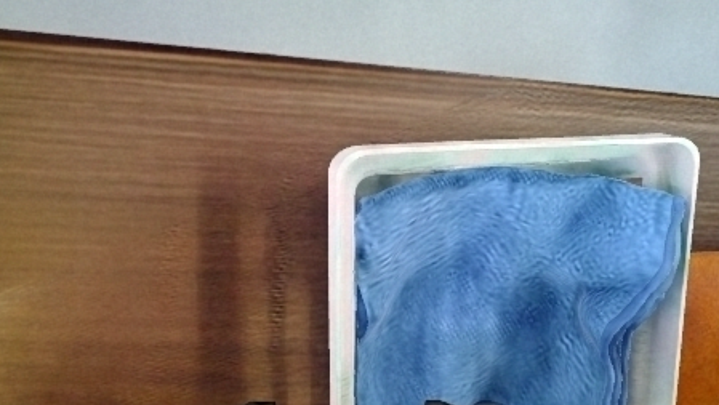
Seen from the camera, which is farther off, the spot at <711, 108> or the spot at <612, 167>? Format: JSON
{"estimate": "spot at <711, 108>"}
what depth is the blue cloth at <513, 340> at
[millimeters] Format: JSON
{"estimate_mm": 266}
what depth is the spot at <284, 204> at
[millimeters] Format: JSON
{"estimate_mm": 261}
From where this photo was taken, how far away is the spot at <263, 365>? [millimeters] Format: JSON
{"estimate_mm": 272}
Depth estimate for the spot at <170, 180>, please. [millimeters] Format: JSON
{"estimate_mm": 251}
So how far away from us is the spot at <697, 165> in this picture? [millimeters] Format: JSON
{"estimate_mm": 218}
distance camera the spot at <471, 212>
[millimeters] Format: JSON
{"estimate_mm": 244}
